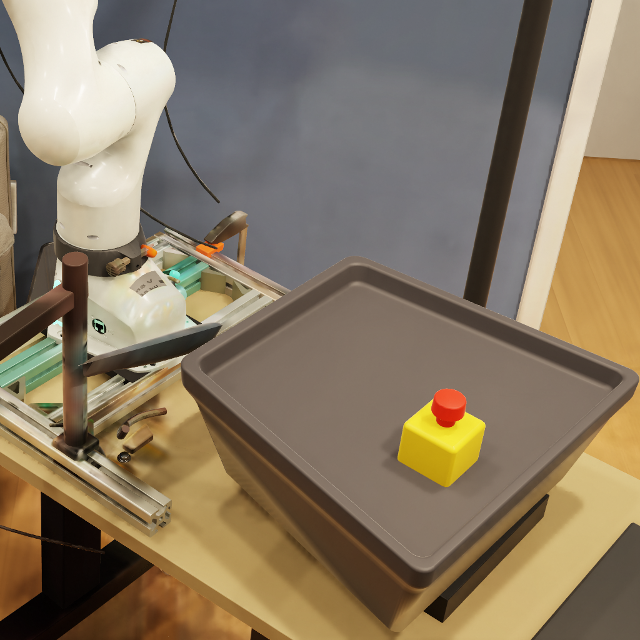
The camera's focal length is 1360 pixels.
Question: How far does the camera sit from the spot at column 389, row 332?
Answer: 1.73 m

Question: Please identify which of the spot at column 507, row 600 and the spot at column 235, row 180 is nearest the camera.
Answer: the spot at column 507, row 600

Question: How long would a straight line from the spot at column 173, row 355 to the spot at column 507, row 600 be?
Answer: 0.51 m

Question: Out of the spot at column 173, row 355 and the spot at column 531, row 264, which is closer in?
Answer: the spot at column 173, row 355

